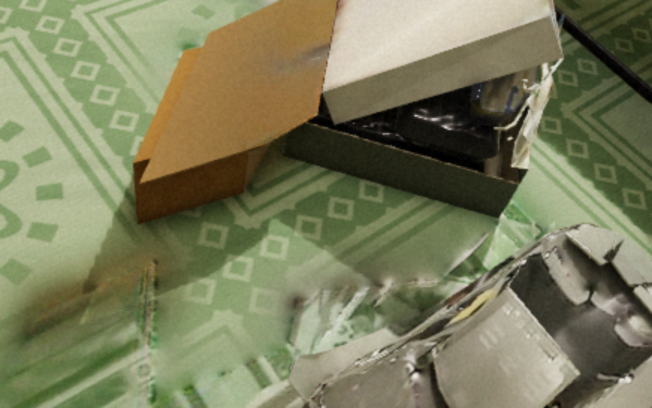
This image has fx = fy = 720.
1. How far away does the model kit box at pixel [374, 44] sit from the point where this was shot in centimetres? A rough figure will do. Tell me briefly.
It's roughly 69 cm from the lens.
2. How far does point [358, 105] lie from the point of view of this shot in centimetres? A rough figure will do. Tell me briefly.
The depth is 69 cm.
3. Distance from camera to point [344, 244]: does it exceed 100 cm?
Nope.
